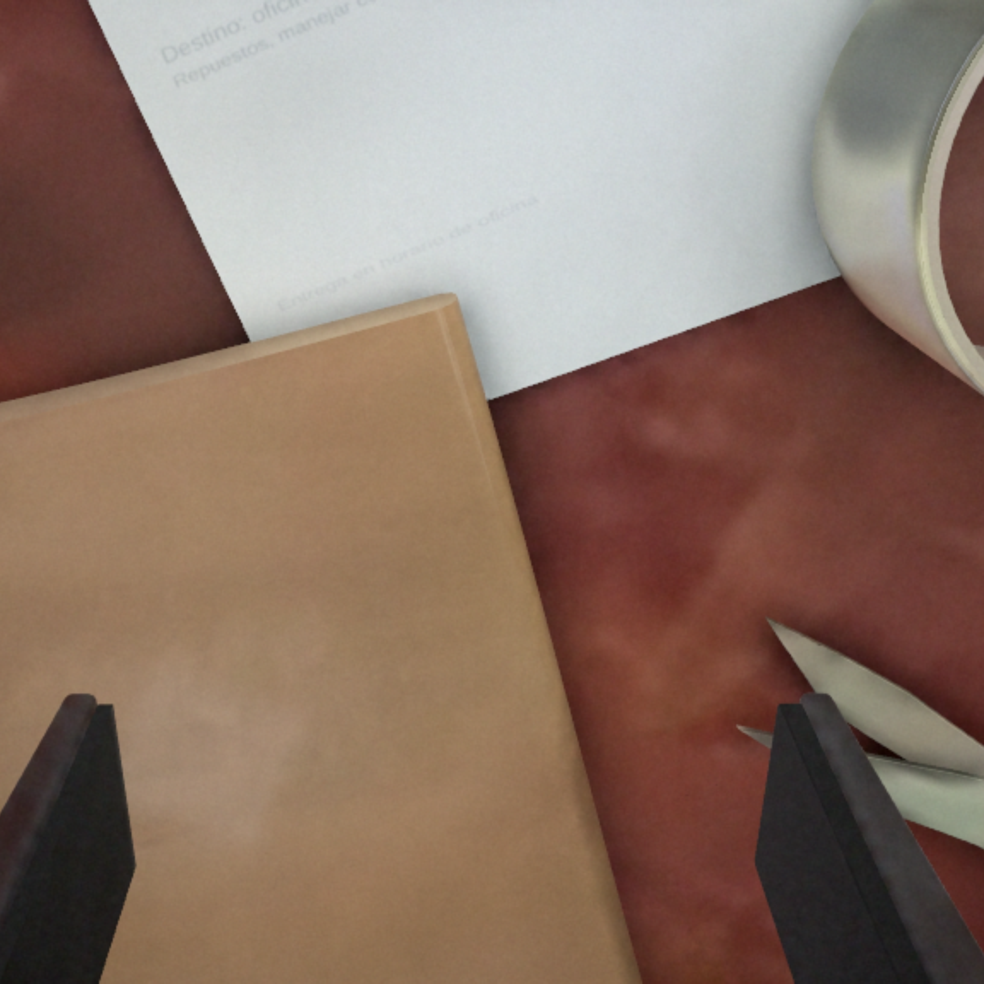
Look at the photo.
<question>am i left of the surface at column 930, row 46</question>
<answer>yep</answer>
<question>Let me know if the surface at column 620, row 972 or the tape roll is nearer to the fingertips.</question>
<answer>the tape roll</answer>
<question>What is the remaining forward travel for the fingers to reach the surface at column 434, row 540? [cm]</question>
<answer>8 cm</answer>
<question>Advance the TCP 3 cm along its approach direction: would it remain short of the surface at column 930, row 46?</question>
<answer>yep</answer>
